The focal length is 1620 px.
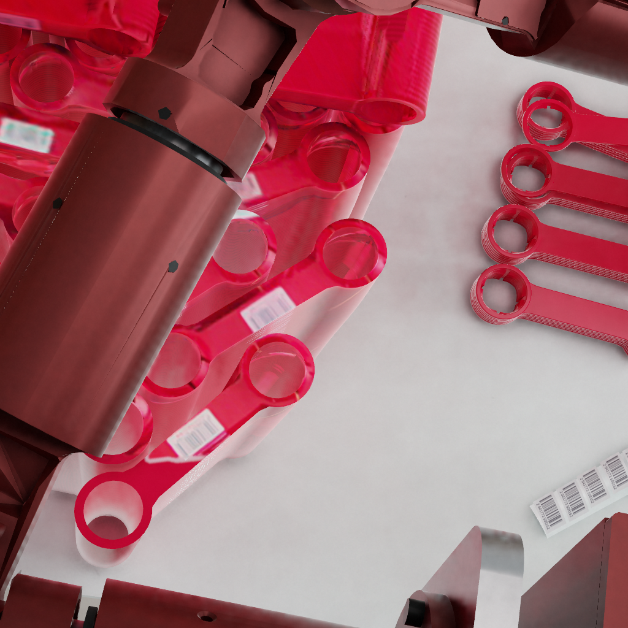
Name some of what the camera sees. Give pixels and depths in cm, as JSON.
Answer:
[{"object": "red wrench", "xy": [567, 306], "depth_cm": 113.0}, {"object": "white barcode label strip", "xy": [593, 489], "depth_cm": 112.2}]

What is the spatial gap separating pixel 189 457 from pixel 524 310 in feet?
1.192

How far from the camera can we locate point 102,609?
56.6cm

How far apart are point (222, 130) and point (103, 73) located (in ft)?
0.880

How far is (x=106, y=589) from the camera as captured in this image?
0.578 metres

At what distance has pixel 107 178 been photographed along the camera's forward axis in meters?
0.631

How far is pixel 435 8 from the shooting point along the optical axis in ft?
2.140

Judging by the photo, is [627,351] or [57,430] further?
[627,351]

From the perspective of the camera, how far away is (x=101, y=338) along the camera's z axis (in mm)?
628

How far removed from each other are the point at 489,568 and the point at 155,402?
1.146ft

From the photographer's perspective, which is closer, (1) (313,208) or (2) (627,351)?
(1) (313,208)

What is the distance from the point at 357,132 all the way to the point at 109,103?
0.262m

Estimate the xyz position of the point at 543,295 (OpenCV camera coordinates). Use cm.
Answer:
(16.0, -1.3, 113.0)

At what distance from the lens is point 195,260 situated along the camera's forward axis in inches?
25.55

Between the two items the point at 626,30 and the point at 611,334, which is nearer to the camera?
the point at 626,30

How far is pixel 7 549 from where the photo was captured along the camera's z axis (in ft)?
2.091

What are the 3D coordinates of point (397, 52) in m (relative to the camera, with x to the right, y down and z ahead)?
(0.044, -0.139, 0.864)

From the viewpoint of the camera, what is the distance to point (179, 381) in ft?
3.211
